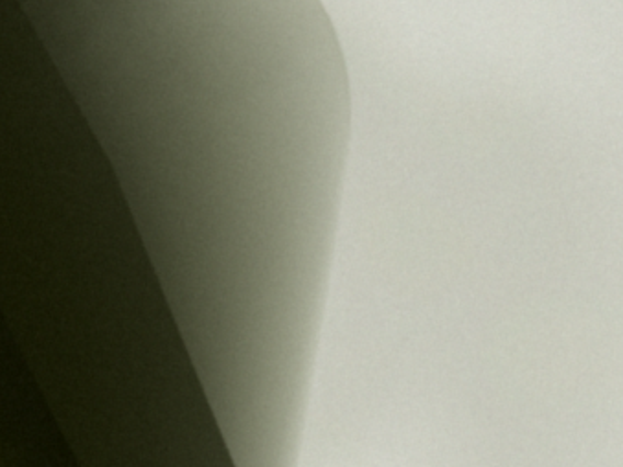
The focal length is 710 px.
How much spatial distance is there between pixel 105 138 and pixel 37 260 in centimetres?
3.0

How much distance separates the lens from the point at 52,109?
0.027 meters

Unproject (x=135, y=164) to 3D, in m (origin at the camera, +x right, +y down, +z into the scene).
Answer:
(-0.014, -0.006, 0.056)

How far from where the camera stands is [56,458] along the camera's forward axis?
0.023 metres

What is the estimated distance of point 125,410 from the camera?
0.026 metres

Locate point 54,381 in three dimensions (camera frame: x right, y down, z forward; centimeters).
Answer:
(-0.9, 0.5, 2.3)

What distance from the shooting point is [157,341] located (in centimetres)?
3.0

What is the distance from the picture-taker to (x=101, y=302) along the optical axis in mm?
26

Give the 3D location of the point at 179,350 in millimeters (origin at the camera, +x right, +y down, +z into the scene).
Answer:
(-6, 5, 31)

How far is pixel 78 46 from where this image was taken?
54 mm

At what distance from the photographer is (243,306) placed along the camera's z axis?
0.242ft

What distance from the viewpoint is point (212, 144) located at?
7.8 centimetres

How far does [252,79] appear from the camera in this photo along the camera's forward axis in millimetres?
109
